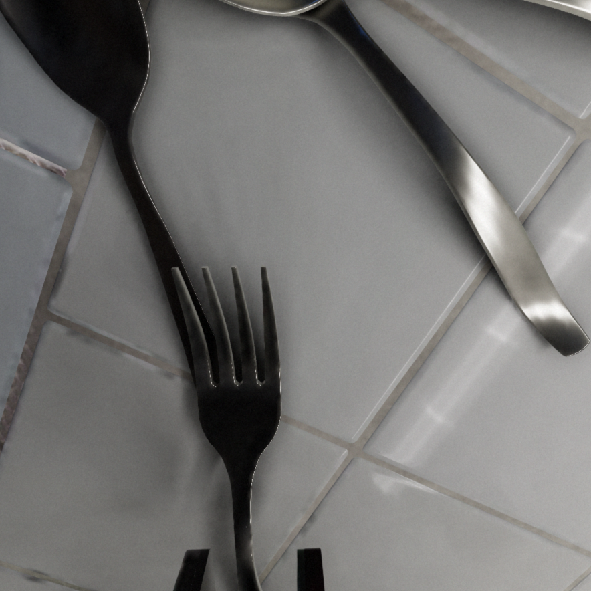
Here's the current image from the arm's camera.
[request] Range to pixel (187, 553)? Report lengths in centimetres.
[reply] 9.5 cm, roughly.
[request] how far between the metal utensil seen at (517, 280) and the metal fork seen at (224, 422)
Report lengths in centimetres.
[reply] Somewhere around 9.2 cm.
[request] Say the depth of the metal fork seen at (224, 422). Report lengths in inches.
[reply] Roughly 4.0 in.
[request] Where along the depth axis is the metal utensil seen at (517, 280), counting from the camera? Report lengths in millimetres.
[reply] Depth: 90 mm.
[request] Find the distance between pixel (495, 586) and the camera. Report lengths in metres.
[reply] Close to 0.136 m.
